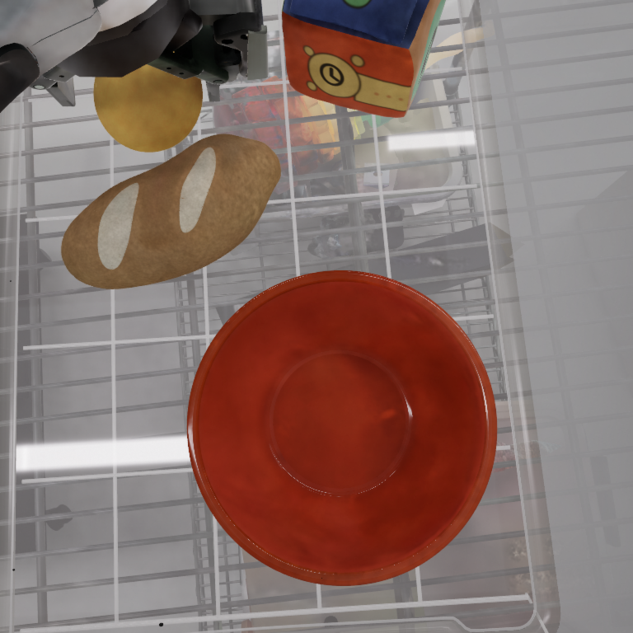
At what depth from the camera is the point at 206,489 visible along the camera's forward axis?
0.947 ft

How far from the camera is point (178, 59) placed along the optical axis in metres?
0.278

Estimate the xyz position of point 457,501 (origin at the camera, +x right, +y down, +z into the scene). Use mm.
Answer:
(73, 95, 292)

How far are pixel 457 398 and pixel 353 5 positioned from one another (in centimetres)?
21.7

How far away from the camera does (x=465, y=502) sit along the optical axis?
0.286 meters

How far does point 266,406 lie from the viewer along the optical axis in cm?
34.4

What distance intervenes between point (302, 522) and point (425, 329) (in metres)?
0.128

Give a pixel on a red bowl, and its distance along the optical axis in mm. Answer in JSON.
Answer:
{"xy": [376, 426], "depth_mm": 343}

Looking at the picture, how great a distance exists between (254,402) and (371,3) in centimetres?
22.7

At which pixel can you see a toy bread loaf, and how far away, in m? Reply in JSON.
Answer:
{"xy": [189, 210], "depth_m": 0.315}

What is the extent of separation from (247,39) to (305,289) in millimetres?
126

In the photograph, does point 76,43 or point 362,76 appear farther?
point 362,76

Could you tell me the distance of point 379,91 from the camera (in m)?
0.343

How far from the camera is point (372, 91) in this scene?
0.345 metres

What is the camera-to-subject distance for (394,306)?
31.7 centimetres

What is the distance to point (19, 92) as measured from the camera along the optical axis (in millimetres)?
178

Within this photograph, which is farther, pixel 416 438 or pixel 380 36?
pixel 416 438

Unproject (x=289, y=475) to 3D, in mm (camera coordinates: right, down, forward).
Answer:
(-16, 95, 337)

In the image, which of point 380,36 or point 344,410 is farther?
point 344,410
